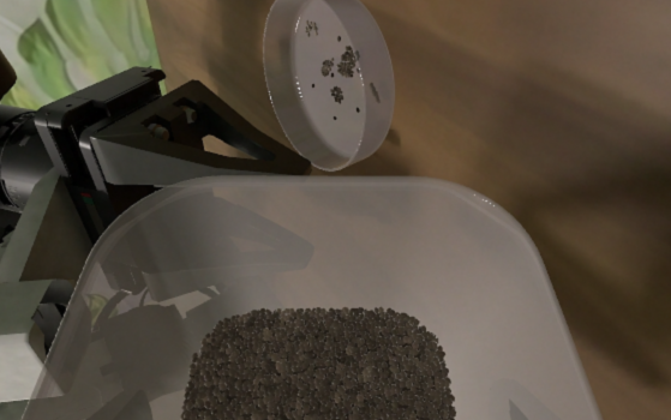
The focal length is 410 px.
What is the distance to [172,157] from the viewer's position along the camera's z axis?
0.521 feet

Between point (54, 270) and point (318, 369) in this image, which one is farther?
point (54, 270)

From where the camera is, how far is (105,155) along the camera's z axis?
0.16 m

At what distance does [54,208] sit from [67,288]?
0.04m

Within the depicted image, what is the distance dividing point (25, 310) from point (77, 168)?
7.1cm

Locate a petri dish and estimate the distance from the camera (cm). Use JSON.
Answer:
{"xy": [289, 49], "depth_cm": 23.8}

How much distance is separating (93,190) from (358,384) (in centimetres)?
13.3

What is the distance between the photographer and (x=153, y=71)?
0.20 m

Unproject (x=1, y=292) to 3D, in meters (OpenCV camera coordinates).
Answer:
(-0.107, 0.026, 0.131)

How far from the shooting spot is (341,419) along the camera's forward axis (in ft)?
0.37

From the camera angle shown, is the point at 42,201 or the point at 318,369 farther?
the point at 42,201

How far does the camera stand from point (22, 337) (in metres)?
0.12

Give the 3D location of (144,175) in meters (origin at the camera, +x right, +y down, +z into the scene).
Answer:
(-0.076, -0.013, 0.162)

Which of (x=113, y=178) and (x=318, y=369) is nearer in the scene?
(x=318, y=369)

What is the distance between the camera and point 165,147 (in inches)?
6.35

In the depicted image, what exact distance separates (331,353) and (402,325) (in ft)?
0.08

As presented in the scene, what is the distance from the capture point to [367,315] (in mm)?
132

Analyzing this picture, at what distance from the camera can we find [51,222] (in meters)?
0.16
